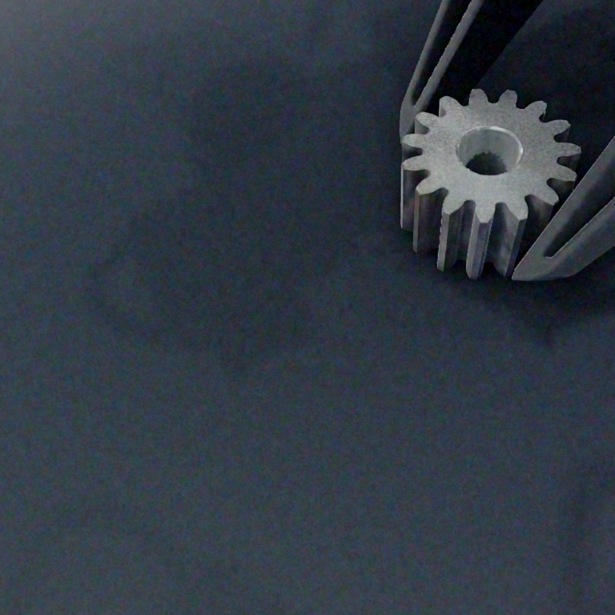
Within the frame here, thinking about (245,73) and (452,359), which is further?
(245,73)

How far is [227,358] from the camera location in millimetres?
179

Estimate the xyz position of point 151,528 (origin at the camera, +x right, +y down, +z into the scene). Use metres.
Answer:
(-0.035, 0.050, 0.159)

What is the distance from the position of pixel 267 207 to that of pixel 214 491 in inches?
3.18

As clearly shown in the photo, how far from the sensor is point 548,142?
0.170 m

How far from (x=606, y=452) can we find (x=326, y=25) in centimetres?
16.0

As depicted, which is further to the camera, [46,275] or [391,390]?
[46,275]

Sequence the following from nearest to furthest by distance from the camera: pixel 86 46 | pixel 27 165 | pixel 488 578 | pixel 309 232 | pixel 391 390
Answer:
pixel 488 578 < pixel 391 390 < pixel 309 232 < pixel 27 165 < pixel 86 46

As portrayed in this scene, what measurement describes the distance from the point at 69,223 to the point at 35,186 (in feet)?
0.065

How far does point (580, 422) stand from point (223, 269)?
0.097 m

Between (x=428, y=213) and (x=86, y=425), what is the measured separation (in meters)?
0.098

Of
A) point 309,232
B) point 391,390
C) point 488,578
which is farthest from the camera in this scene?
point 309,232

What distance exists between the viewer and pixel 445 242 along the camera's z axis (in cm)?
17.3

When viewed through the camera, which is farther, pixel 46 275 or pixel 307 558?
pixel 46 275

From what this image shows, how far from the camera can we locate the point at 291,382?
0.569 ft

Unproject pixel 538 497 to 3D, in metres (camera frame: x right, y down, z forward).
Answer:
(0.050, 0.041, 0.154)

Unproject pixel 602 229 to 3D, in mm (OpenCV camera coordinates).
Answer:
(61, -16, 147)

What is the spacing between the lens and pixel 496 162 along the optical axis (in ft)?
0.601

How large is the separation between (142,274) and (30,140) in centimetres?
6.8

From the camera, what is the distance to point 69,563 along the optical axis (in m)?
0.157

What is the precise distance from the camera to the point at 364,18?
9.29 inches

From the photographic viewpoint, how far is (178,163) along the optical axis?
0.213 meters

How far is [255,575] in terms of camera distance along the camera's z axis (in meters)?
0.152
